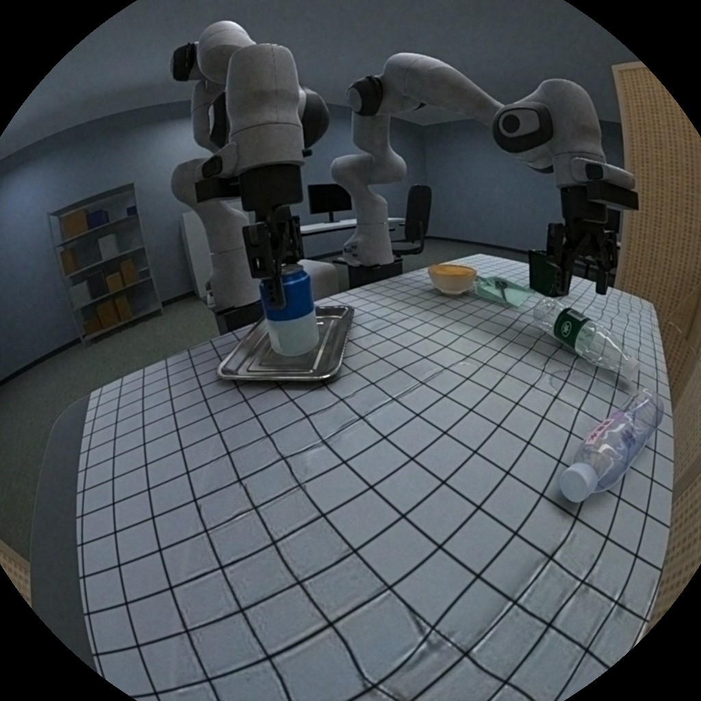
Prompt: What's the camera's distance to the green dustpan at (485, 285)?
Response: 66.3 centimeters

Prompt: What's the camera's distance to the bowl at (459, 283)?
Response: 57.8 centimeters

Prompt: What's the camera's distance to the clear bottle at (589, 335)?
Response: 31.8 centimeters

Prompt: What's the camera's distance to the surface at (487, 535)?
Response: 16.5 centimeters

